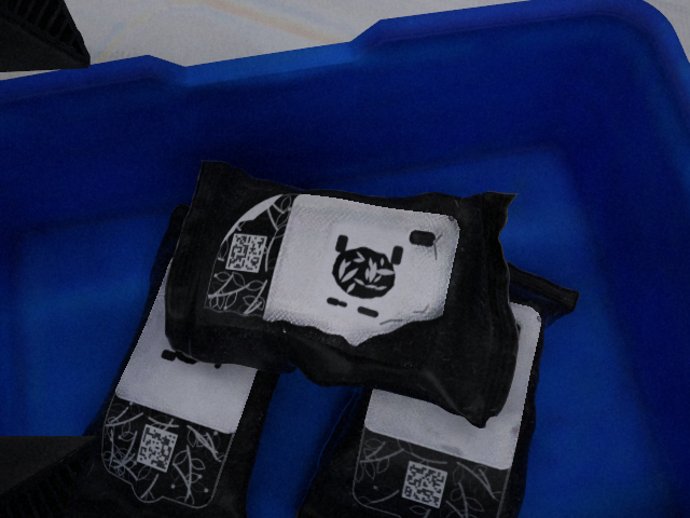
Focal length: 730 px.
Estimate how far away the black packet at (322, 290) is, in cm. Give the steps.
Real size ≈ 13.2 cm
Opposite edges: (168, 272), (512, 312)
Size in the image = √((512 − 168)² + (312 − 272)²) = 346 px
Depth = focal length × real size / size in the image = 730 × 13.2 / 346 = 27.8 cm
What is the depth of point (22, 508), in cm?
14.3
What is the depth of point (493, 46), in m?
0.299
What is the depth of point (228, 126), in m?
0.313
